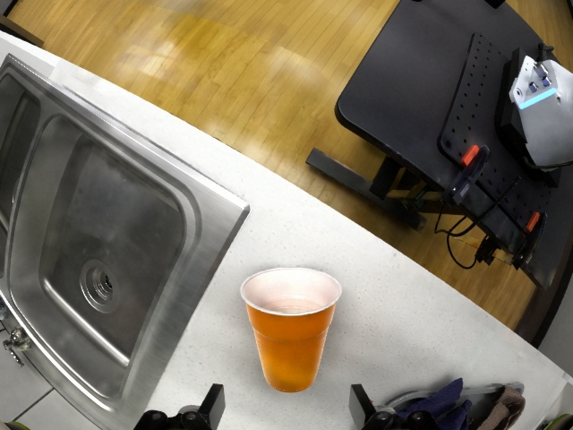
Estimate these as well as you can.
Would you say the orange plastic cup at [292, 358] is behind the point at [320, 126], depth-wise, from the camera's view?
No
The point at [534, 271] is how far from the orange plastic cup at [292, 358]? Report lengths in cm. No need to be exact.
50 cm
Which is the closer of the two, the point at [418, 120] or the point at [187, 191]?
The point at [187, 191]
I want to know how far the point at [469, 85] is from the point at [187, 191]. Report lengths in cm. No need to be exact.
44 cm
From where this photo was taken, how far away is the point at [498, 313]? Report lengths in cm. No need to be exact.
114 cm
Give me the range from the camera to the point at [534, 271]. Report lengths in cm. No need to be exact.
31 cm
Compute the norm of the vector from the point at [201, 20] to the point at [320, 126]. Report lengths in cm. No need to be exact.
96 cm
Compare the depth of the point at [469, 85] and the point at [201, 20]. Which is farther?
The point at [201, 20]
